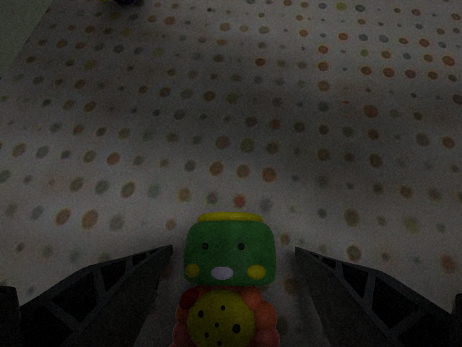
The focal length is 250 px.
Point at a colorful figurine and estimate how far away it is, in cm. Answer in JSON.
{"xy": [248, 254], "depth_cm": 9.8}
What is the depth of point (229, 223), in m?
0.104
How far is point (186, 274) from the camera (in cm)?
10.4
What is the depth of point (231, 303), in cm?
9.2
